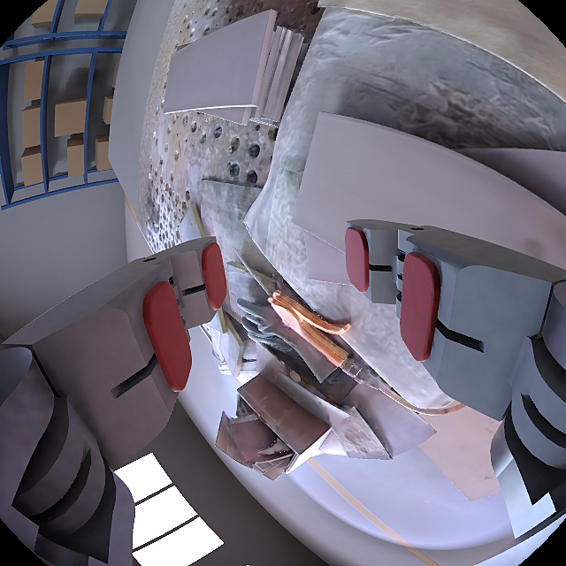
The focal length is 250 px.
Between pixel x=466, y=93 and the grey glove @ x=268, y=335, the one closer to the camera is pixel x=466, y=93.
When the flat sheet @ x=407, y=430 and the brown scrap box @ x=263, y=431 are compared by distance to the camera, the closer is the flat sheet.
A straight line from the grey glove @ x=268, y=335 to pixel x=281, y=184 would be 24 cm long.
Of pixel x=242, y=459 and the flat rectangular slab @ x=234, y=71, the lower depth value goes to the flat rectangular slab @ x=234, y=71.
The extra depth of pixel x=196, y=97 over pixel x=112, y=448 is 24 cm.
